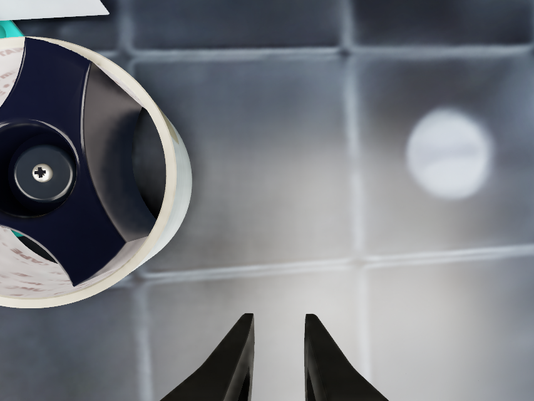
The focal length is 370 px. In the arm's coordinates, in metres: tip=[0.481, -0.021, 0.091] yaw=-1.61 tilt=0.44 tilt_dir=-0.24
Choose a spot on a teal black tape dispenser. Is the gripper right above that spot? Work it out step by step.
Teal black tape dispenser: pixel (37, 138)
Where the gripper would land: (269, 285)
Error right in the picture ≈ -0.083 m
Error up in the picture ≈ 0.060 m
Picture right, in the arm's axes = (cos(yaw), sin(yaw)) = (cos(-1.61), sin(-1.61)) = (-0.039, -0.999)
Picture up, in the arm's axes = (-sin(yaw), cos(yaw)) = (0.999, -0.039)
Move = error right * picture right + error up * picture up = -0.083 * (-0.039, -0.999) + 0.060 * (0.999, -0.039) = (0.063, 0.081) m
Goal = tip + move = (0.481, -0.021) + (0.063, 0.081) = (0.544, 0.060) m
Length of the move = sqrt(0.063^2 + 0.081^2) = 0.103 m
Lined up (within 0.02 m)? 0.103 >= 0.02, so no
